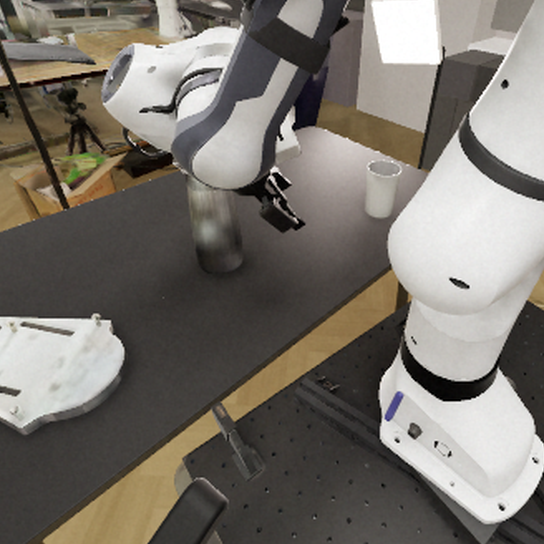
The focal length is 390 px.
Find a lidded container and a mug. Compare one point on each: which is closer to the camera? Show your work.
Lidded container: pixel (224, 249), depth ≈ 77.5 cm
Mug: pixel (390, 171), depth ≈ 99.0 cm
Depths: 77.5 < 99.0
Closer to the camera: lidded container
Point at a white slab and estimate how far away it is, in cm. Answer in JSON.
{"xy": [27, 355], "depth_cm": 61.7}
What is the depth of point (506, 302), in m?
0.399
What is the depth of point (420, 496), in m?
0.500
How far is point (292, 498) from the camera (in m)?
0.494
